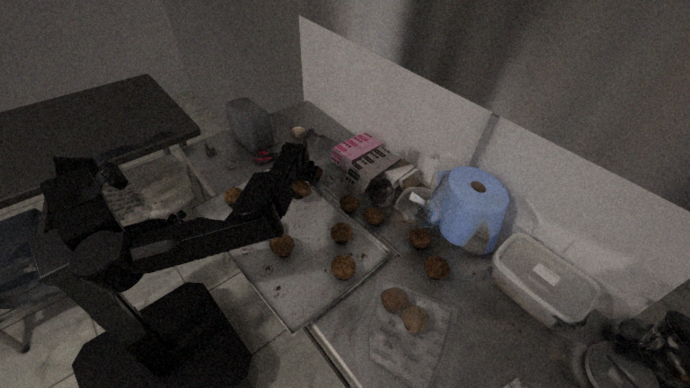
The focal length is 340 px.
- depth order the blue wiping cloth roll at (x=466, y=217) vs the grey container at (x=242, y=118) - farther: The grey container.
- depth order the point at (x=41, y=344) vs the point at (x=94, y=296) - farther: The point at (x=41, y=344).
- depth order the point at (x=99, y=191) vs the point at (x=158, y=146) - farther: The point at (x=158, y=146).
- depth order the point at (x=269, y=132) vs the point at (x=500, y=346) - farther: The point at (x=269, y=132).
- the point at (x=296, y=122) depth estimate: 164 centimeters.
